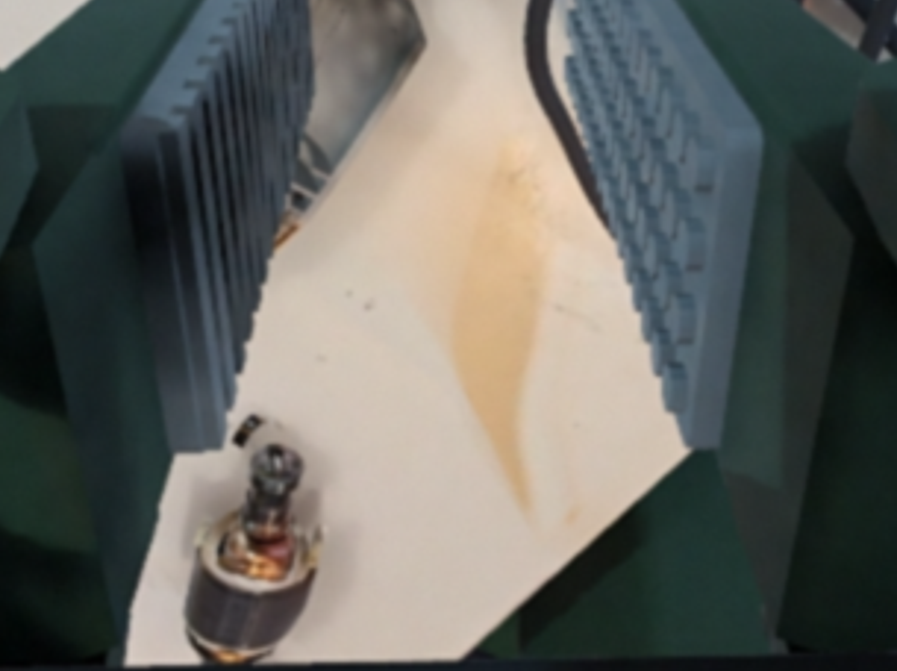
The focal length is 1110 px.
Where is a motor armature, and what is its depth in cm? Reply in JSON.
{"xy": [227, 610], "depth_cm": 36.8}
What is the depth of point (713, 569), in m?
0.761
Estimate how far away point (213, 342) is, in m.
0.068
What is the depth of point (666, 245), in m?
0.073
